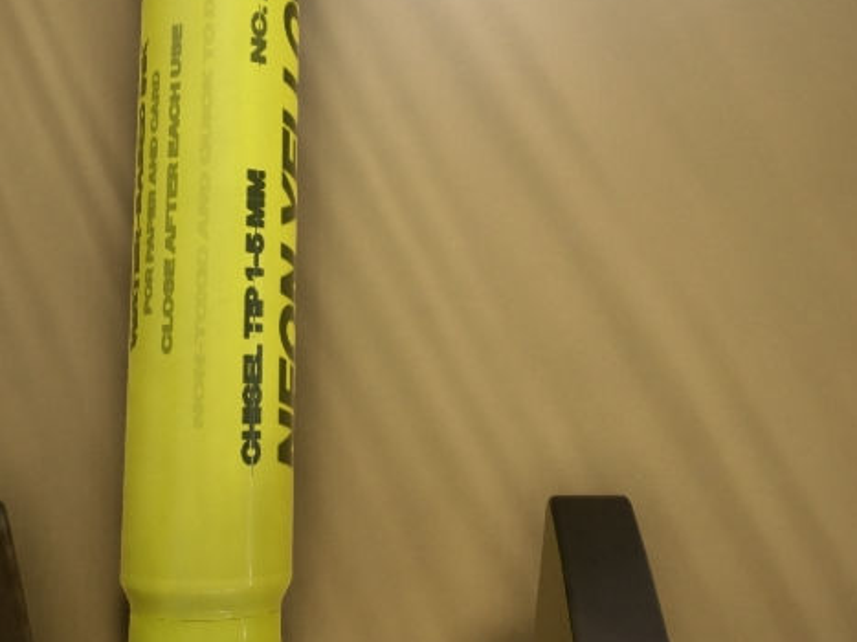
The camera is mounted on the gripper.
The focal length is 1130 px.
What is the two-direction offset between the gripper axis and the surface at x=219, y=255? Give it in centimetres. 0.6 centimetres left; 2.5 centimetres up
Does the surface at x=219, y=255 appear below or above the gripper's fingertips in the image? Above
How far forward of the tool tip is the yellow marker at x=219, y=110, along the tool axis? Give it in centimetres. 2.4 centimetres
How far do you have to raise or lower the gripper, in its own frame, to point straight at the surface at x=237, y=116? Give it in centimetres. 3.6 centimetres up
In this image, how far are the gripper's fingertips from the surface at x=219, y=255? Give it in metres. 0.030 metres
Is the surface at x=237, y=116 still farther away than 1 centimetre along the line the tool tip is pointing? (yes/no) Yes
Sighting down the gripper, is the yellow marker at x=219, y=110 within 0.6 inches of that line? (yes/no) No
